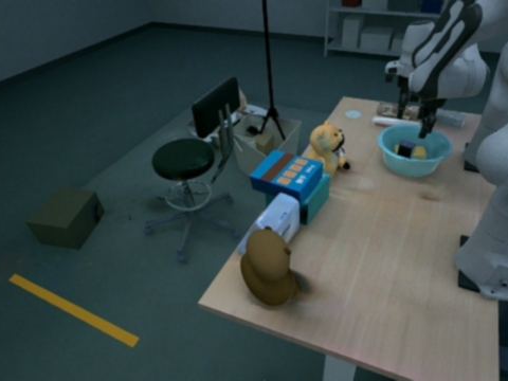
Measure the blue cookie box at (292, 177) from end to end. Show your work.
Physical size ~ 17.2 cm
Endpoints: (258, 166), (315, 185)
Size in the image = sqrt((315 - 258)**2 + (185 - 166)**2) = 60 px
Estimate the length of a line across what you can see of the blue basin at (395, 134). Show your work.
Physical size ~ 21.4 cm
Endpoints: (383, 150), (451, 150)
Size in the image = 451 - 383 = 68 px
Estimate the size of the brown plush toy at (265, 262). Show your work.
Physical size ~ 17.7 cm
Endpoints: (253, 231), (282, 303)
Size in the image = sqrt((282 - 253)**2 + (303 - 231)**2) = 78 px
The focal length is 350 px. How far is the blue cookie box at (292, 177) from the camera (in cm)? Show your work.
Distance = focal length * physical size / size in the image = 350 * 17.2 / 60 = 100.3 cm
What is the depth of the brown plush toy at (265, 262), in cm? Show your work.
Distance = focal length * physical size / size in the image = 350 * 17.7 / 78 = 79.4 cm
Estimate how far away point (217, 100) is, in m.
1.30
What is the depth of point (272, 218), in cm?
85.8
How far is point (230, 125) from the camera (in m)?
1.41
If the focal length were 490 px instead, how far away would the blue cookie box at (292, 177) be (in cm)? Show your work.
Distance = focal length * physical size / size in the image = 490 * 17.2 / 60 = 140.5 cm
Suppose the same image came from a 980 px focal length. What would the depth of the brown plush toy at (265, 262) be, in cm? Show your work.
Distance = focal length * physical size / size in the image = 980 * 17.7 / 78 = 222.4 cm
